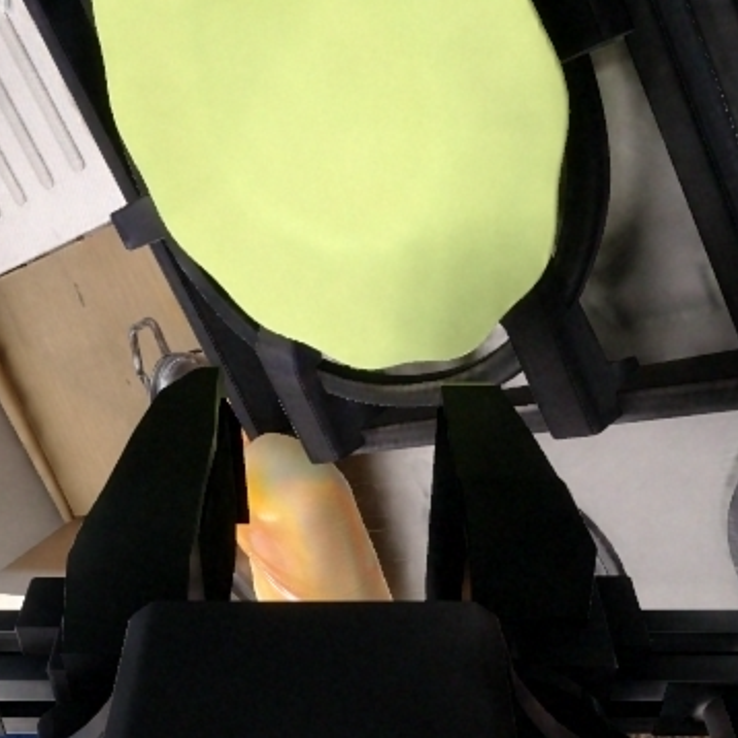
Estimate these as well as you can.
(1) Estimate the camera's range to the light green plate at x=246, y=73.
Solution: Approx. 171 mm.
(2) From this vantage point, how far off is the spot at x=205, y=242?
Solution: Approx. 195 mm.
(3) Compared with the spot at x=421, y=304, is the spot at x=326, y=510 farther from the camera? Answer yes or no.
Solution: Yes.
(4) Which object has the greater depth, the spot at x=297, y=15 or the spot at x=130, y=572?
Solution: The spot at x=297, y=15.
